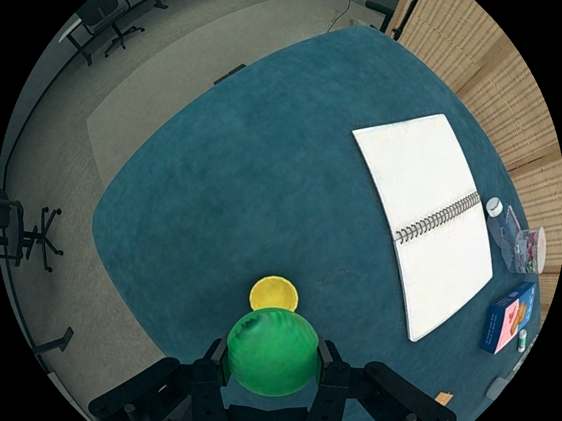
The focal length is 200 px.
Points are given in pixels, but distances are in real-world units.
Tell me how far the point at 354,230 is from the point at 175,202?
0.695 ft

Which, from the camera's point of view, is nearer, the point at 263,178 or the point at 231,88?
the point at 263,178

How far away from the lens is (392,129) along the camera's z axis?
0.23m

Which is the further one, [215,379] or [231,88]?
[231,88]

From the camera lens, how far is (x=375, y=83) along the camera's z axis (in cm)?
24.6

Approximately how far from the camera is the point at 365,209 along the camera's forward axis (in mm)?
214

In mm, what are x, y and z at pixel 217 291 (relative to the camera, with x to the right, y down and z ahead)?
(-71, 91, 199)

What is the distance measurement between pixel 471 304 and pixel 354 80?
1.360 feet

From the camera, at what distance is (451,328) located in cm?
18.5

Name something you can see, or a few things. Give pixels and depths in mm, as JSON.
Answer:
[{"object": "white spiral notebook", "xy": [447, 250], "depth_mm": 198}, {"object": "clear plastic bottle", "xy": [502, 230], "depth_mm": 176}, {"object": "green ball", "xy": [263, 339], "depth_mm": 90}]

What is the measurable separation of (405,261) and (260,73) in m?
0.32

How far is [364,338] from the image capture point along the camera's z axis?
189mm

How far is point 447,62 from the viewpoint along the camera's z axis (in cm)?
48.1

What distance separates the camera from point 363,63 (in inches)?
9.96

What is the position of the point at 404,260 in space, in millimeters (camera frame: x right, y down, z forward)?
(146, 59, 197)

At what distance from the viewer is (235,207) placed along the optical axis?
0.21 metres

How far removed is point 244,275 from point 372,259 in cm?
14.6
